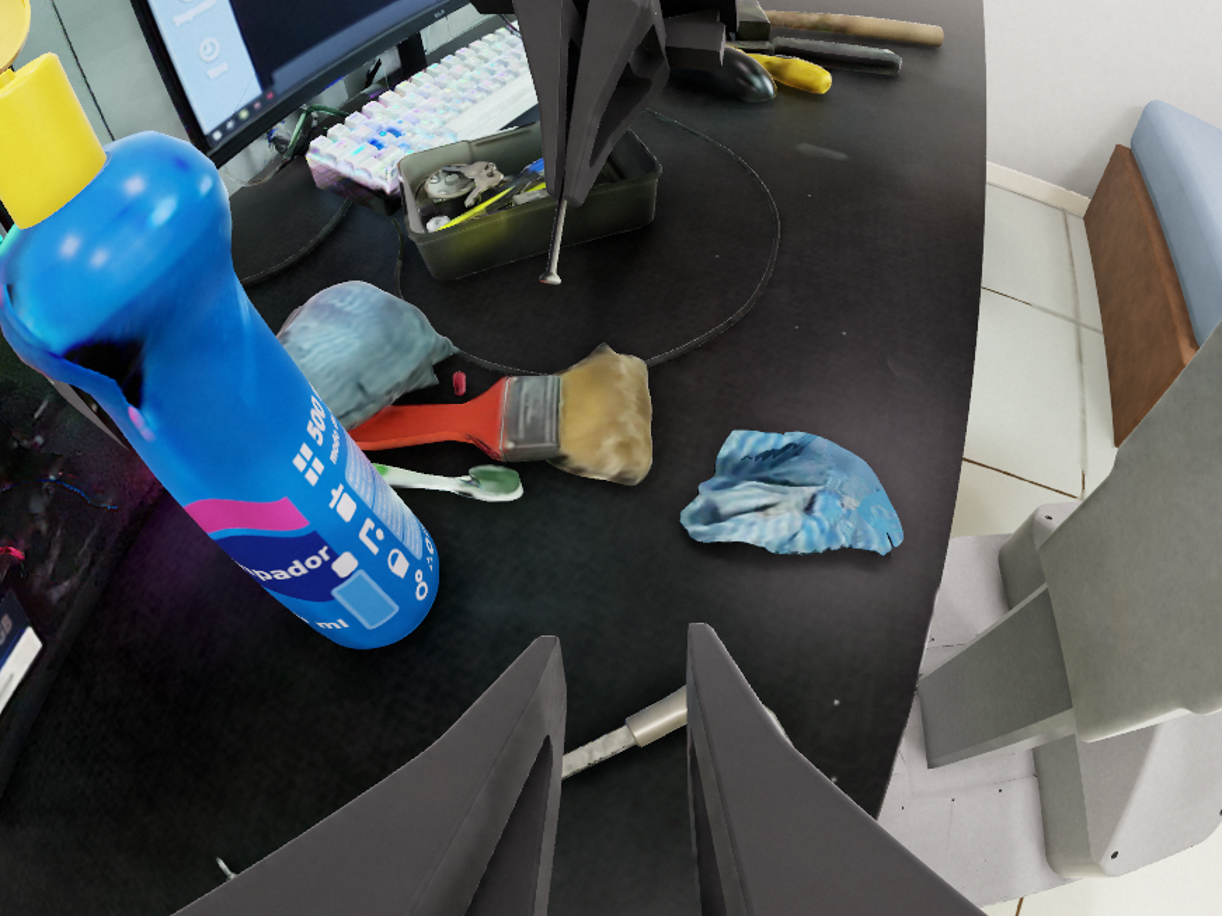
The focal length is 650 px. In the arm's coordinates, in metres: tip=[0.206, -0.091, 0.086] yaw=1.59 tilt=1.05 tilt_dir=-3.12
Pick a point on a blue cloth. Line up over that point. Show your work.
Blue cloth: at (780, 512)
Spot straight below the gripper: (651, 760)
Error right in the picture ≈ 0.055 m
Error up in the picture ≈ 0.102 m
Picture right, in the arm's axes = (cos(yaw), sin(yaw)) = (cos(1.59), sin(1.59)) = (-0.019, 1.000)
Picture up, in the arm's axes = (-sin(yaw), cos(yaw)) = (-1.000, -0.019)
Move = error right × picture right + error up × picture up = 0.055 × (-0.019, 1.000) + 0.102 × (-1.000, -0.019) = (-0.103, 0.053) m
Target = tip + move = (0.206, -0.091) + (-0.103, 0.053) = (0.103, -0.038) m
Length of the move = √((-0.103)² + 0.053²) = 0.116 m
Lined up to begin with (within 0.02 m)? 0.116 ≥ 0.02, so no
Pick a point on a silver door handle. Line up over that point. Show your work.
Silver door handle: at (669, 706)
Spot straight below the gripper: (651, 760)
Error right in the picture ≈ 0.007 m
Error up in the picture ≈ 0.019 m
Picture right, in the arm's axes = (cos(yaw), sin(yaw)) = (cos(1.59), sin(1.59)) = (-0.019, 1.000)
Picture up, in the arm's axes = (-sin(yaw), cos(yaw)) = (-1.000, -0.019)
Move = error right × picture right + error up × picture up = 0.007 × (-0.019, 1.000) + 0.019 × (-1.000, -0.019) = (-0.019, 0.007) m
Target = tip + move = (0.206, -0.091) + (-0.019, 0.007) = (0.187, -0.084) m
Length of the move = √((-0.019)² + 0.007²) = 0.02025 m
Lined up to begin with (within 0.02 m)? 0.02025 ≥ 0.02, so no
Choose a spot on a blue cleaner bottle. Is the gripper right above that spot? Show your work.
Blue cleaner bottle: at (314, 522)
Spot straight below the gripper: (651, 760)
Error right in the picture ≈ -0.103 m
Error up in the picture ≈ 0.053 m
Picture right, in the arm's axes = (cos(yaw), sin(yaw)) = (cos(1.59), sin(1.59)) = (-0.019, 1.000)
Picture up, in the arm's axes = (-sin(yaw), cos(yaw)) = (-1.000, -0.019)
Move = error right × picture right + error up × picture up = -0.103 × (-0.019, 1.000) + 0.053 × (-1.000, -0.019) = (-0.051, -0.104) m
Target = tip + move = (0.206, -0.091) + (-0.051, -0.104) = (0.155, -0.195) m
Length of the move = √((-0.051)² + (-0.104)²) = 0.116 m
Lined up (within 0.02 m)? 0.116 ≥ 0.02, so no
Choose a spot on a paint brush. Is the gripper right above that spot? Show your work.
Paint brush: at (582, 406)
Spot straight below the gripper: (651, 760)
Error right in the picture ≈ -0.033 m
Error up in the picture ≈ 0.158 m
Picture right, in the arm's axes = (cos(yaw), sin(yaw)) = (cos(1.59), sin(1.59)) = (-0.019, 1.000)
Picture up, in the arm's axes = (-sin(yaw), cos(yaw)) = (-1.000, -0.019)
Move = error right × picture right + error up × picture up = -0.033 × (-0.019, 1.000) + 0.158 × (-1.000, -0.019) = (-0.157, -0.036) m
Target = tip + move = (0.206, -0.091) + (-0.157, -0.036) = (0.049, -0.127) m
Length of the move = √((-0.157)² + (-0.036)²) = 0.161 m
Lined up (within 0.02 m)? 0.161 ≥ 0.02, so no
